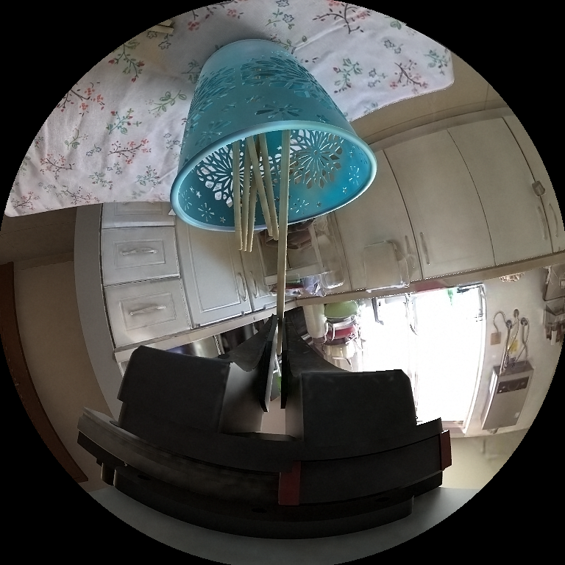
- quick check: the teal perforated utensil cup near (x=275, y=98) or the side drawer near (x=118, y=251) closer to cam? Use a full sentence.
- Between the teal perforated utensil cup near (x=275, y=98) and the side drawer near (x=118, y=251), the one closer to the camera is the teal perforated utensil cup.
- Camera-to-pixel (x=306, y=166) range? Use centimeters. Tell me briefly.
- The z-distance from the camera to pixel (x=306, y=166) is 16.4 centimetres.
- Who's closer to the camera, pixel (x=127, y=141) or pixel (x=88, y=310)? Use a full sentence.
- Between pixel (x=127, y=141) and pixel (x=88, y=310), the one closer to the camera is pixel (x=127, y=141).
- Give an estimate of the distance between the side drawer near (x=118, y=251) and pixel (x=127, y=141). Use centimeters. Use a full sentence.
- Measured in 3D, the distance from the side drawer near (x=118, y=251) to pixel (x=127, y=141) is 57.1 centimetres.
